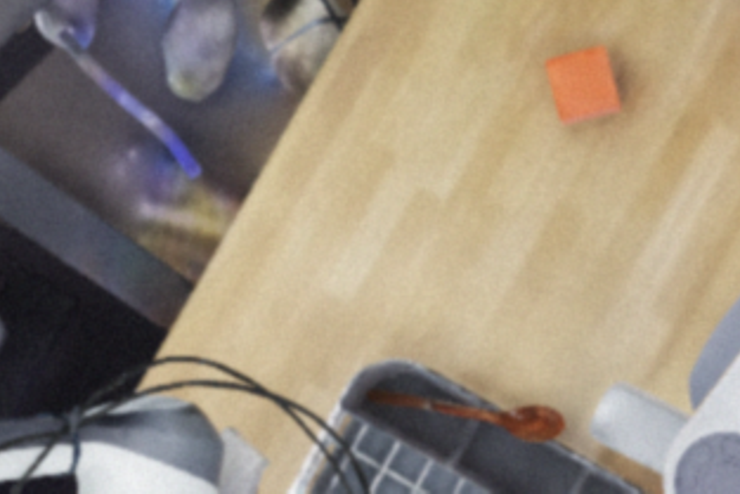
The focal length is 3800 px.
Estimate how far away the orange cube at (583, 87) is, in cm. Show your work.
Actual size ≈ 5.6 cm
Endpoints: (575, 52), (591, 118)
Apparent size = √((591 − 575)² + (118 − 52)²) = 68 px
Depth = focal length × actual size / apparent size = 3800 × 5.6 / 68 = 312.9 cm
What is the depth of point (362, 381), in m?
3.043
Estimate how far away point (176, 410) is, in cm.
260.5
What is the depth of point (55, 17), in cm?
335.5
